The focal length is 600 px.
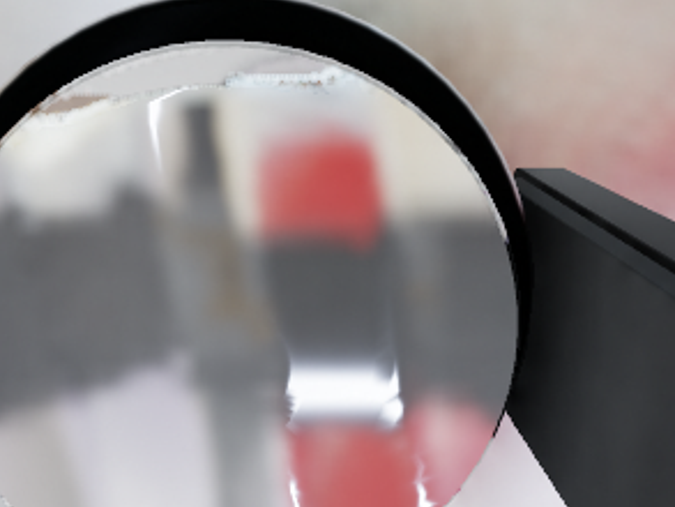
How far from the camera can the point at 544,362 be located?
7.0cm

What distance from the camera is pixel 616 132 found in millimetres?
127

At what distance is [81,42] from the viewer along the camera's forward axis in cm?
5.9

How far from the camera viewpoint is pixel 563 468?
67 mm

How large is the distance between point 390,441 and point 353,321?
0.014 m

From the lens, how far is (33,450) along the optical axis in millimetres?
57

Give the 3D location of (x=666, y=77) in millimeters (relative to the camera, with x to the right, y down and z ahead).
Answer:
(61, -33, 125)

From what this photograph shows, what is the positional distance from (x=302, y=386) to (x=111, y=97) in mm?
31

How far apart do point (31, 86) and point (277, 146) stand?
1.12 inches

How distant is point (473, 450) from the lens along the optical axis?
6.4 centimetres

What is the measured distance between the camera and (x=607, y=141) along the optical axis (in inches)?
5.03

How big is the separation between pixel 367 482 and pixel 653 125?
0.099 m

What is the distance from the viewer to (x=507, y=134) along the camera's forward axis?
0.414 feet

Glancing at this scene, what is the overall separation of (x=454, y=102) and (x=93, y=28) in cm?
3.8

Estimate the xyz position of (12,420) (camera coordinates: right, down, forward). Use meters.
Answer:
(-0.032, 0.017, 0.056)

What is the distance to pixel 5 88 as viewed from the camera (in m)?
0.059

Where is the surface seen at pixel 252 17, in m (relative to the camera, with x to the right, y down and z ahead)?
(-0.009, -0.024, 0.061)

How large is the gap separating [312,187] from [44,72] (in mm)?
31
